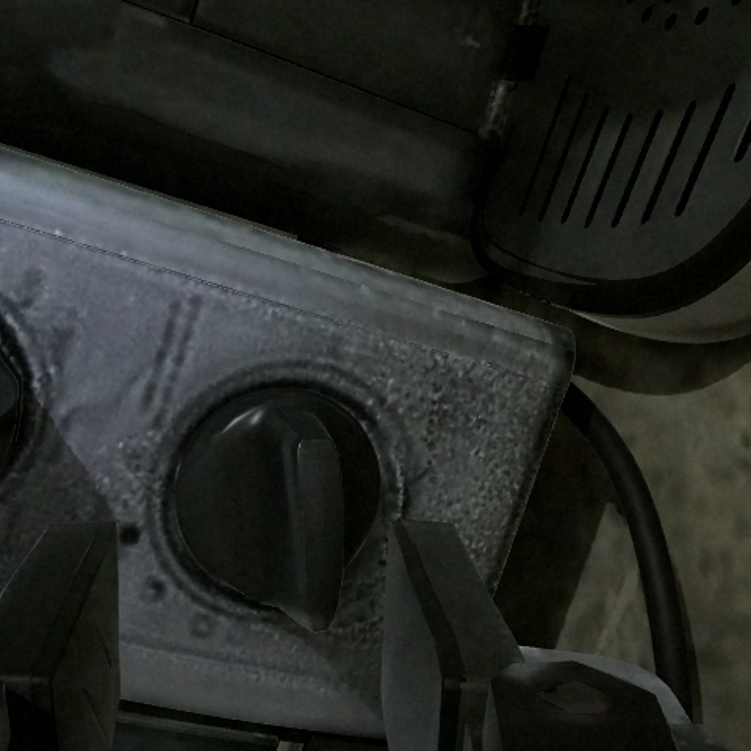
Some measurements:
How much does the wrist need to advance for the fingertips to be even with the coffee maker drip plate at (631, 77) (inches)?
4.2 in

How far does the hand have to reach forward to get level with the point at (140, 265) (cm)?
5.1 cm

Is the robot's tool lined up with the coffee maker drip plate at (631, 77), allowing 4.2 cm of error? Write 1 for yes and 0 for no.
0

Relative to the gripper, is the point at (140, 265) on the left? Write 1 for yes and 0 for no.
1

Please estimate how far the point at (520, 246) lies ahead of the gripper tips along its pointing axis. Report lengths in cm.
11.9 cm

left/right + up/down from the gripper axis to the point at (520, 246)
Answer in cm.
Right 5.8 cm, then up 2.9 cm

